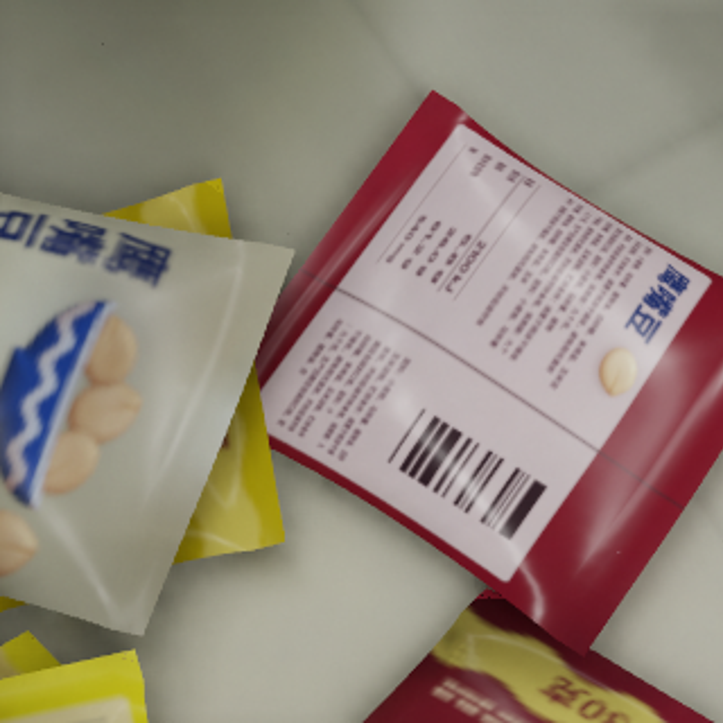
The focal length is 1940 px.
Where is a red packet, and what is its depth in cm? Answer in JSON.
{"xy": [448, 276], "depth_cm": 48.6}
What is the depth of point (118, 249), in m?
0.47
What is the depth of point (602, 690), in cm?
46.2
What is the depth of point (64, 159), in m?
0.51
